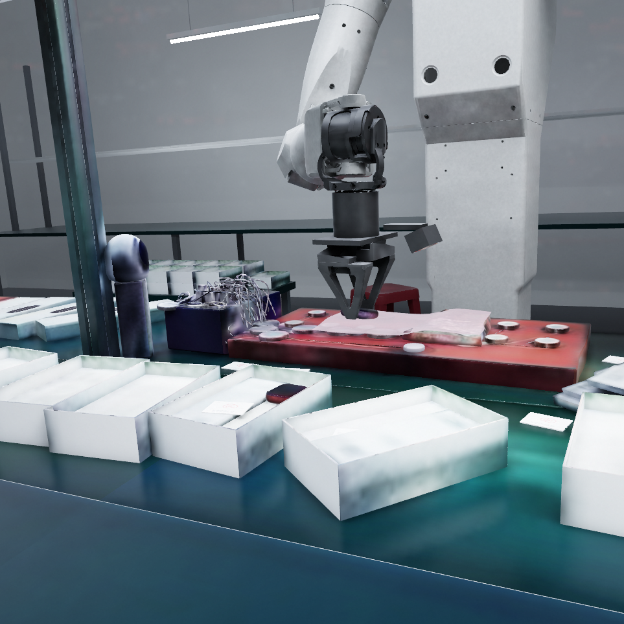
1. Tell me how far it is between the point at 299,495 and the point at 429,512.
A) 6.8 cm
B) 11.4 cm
B
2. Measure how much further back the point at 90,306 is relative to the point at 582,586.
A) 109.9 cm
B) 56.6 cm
B
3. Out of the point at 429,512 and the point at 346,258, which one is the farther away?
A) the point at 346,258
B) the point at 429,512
A
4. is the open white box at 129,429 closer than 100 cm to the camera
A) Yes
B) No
A
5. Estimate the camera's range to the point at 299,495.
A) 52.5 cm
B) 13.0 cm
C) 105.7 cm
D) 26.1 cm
A
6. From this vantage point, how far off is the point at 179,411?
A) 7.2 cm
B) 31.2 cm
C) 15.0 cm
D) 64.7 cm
D
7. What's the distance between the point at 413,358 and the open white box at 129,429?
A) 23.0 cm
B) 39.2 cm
B
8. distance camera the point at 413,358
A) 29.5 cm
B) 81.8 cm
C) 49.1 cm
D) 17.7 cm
B
